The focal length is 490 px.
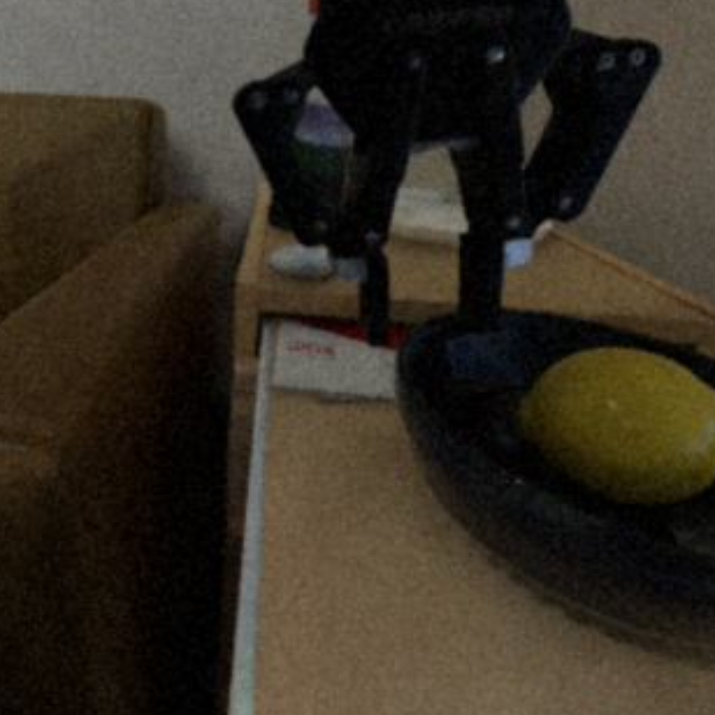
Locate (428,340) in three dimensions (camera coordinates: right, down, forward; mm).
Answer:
(32, -16, 303)

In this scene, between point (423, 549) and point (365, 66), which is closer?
point (365, 66)

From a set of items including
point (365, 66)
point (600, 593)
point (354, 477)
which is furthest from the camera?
point (354, 477)

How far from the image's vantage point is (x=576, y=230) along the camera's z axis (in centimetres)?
83.1

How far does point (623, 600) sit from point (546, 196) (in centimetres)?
13.3

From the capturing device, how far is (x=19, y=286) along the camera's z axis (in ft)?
2.247

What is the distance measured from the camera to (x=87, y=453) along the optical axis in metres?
0.299

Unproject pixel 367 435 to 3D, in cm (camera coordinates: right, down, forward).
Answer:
(-0.3, 3.9, 30.4)

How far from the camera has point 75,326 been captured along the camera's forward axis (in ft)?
1.137

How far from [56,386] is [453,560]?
23.7cm

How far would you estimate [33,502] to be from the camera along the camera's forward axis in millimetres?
260

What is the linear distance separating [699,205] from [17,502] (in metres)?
0.712

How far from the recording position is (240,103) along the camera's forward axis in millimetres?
139

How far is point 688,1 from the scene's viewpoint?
0.624 meters

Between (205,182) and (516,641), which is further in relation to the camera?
(205,182)

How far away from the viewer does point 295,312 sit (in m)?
0.396

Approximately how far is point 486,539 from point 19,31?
3.862 ft

